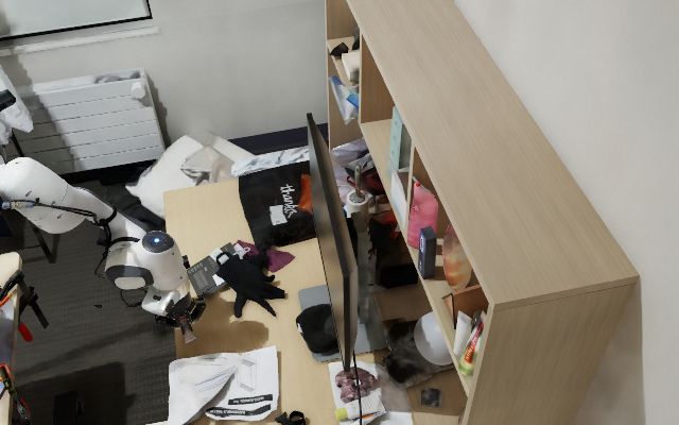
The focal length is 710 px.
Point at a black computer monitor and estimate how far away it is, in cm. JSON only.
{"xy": [349, 268], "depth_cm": 145.6}
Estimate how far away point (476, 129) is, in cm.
132.5
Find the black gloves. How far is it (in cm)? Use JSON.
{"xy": [237, 274], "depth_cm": 202.2}
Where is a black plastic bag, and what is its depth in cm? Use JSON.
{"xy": [285, 225], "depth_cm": 217.4}
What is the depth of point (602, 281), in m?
1.070
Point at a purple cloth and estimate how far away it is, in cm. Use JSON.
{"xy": [272, 266], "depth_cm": 209.8}
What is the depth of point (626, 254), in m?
1.106
